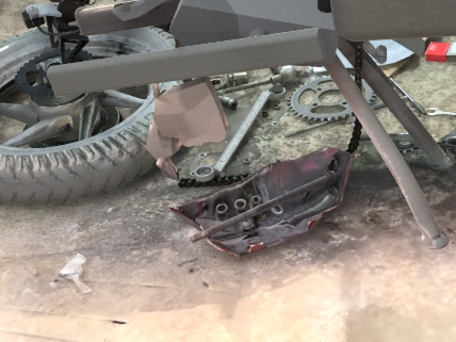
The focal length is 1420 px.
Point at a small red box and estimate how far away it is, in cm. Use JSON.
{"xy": [439, 54], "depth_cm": 317.4}
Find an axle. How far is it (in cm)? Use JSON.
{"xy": [330, 177], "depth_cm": 281.7}
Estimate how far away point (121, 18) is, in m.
2.792
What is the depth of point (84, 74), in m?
2.670
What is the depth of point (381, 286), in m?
2.604
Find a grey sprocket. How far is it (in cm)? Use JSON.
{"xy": [305, 111], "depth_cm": 310.7}
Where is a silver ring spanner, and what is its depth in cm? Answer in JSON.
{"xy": [214, 171], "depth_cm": 296.1}
